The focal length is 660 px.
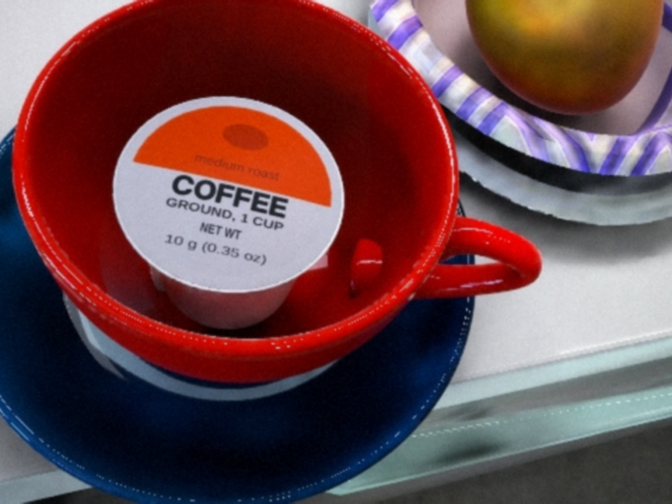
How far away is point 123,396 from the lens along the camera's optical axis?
172 millimetres

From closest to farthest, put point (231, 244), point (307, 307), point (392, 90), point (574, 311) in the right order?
1. point (231, 244)
2. point (392, 90)
3. point (307, 307)
4. point (574, 311)

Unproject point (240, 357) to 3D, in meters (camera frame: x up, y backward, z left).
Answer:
(-0.019, -0.119, 0.017)

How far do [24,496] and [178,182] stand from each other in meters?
0.108

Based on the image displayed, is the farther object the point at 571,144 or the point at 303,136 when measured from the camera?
the point at 571,144

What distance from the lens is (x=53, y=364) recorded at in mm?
169

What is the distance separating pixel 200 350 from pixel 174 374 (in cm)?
6.5

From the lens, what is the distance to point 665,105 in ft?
0.784

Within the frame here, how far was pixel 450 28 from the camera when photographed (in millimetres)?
255

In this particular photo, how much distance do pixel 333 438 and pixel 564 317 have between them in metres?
0.089

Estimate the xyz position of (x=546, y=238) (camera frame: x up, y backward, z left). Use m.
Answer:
(0.005, -0.223, -0.072)

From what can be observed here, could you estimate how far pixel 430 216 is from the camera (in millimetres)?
150

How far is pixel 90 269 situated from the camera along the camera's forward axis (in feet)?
0.506

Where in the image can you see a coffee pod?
[207, 226]

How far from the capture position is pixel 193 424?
171 mm

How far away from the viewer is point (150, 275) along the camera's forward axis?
0.587ft

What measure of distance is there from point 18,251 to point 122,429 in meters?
0.056

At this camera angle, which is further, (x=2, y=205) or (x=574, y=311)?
(x=574, y=311)
